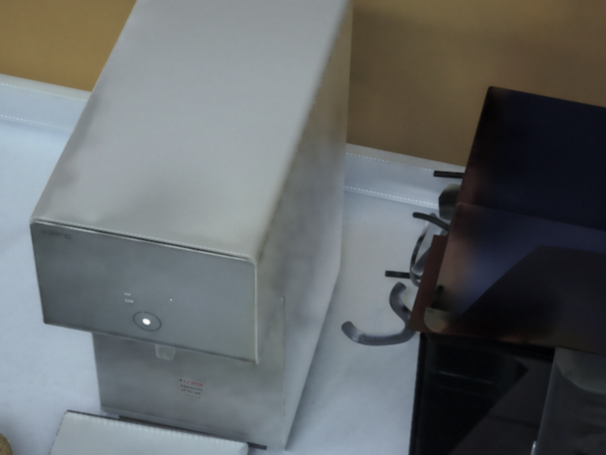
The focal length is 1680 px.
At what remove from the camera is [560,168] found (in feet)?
4.636

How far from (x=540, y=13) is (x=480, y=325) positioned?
44.2 cm

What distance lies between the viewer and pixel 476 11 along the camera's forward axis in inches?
64.04

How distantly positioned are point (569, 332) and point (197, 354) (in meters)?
0.381

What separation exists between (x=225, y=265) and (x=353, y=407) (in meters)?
0.416

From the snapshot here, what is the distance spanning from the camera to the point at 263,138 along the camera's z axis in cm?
133.2

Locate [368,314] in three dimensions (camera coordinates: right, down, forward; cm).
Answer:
(6.7, 8.9, 171.1)

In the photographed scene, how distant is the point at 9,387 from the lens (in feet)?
5.391

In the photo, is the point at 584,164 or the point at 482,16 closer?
the point at 584,164

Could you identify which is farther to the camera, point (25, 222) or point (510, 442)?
point (25, 222)

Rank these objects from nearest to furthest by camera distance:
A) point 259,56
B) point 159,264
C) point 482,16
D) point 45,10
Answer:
point 159,264, point 259,56, point 482,16, point 45,10

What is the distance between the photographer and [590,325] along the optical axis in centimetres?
126.9

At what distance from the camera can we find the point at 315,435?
5.283ft

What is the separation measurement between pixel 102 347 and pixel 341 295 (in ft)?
0.985

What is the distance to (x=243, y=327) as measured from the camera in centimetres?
130.9

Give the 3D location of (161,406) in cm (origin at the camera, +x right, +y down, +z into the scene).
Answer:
(-13.3, 16.8, 157.6)

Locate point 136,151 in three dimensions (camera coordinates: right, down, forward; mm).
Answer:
(-131, -60, 1321)

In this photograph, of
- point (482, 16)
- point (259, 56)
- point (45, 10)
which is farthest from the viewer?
point (45, 10)

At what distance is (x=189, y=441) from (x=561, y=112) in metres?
0.461

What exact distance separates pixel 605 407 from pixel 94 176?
0.426m

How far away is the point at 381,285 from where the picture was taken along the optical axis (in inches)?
68.41

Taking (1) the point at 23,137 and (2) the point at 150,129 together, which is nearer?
(2) the point at 150,129

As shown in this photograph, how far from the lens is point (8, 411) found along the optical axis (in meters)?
1.624
